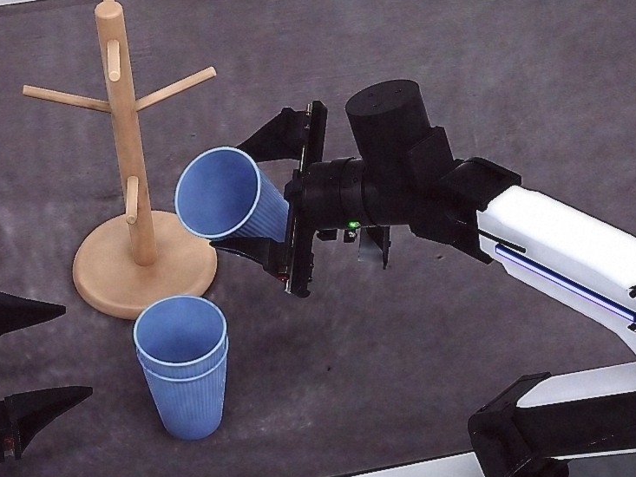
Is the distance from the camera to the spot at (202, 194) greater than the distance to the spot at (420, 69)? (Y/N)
N

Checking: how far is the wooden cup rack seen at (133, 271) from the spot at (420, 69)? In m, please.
0.44

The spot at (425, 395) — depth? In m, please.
1.54

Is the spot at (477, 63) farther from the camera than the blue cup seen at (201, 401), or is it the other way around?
spot at (477, 63)

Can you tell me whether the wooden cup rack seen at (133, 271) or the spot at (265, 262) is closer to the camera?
spot at (265, 262)

